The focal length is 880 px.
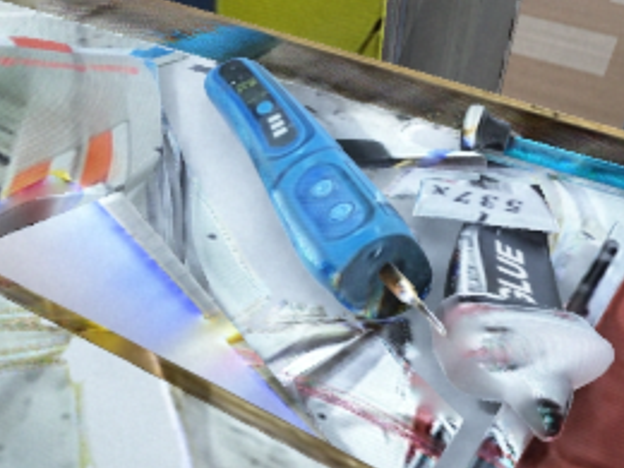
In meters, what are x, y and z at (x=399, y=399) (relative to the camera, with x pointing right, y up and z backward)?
(0.023, -0.046, -0.271)

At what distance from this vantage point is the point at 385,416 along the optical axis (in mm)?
267

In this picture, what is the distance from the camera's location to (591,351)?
0.829 feet

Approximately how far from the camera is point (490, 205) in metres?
0.31

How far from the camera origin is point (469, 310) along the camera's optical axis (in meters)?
0.27

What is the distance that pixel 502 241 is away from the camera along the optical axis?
30.4cm

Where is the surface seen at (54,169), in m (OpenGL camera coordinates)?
(-0.093, 0.023, -0.307)

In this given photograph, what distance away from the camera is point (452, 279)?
283 mm

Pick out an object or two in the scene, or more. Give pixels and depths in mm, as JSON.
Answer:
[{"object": "thin blue screwdriver", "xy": [541, 154], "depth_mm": 336}]

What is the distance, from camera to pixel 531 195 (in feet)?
1.04

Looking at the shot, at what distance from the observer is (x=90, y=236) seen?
0.949 ft
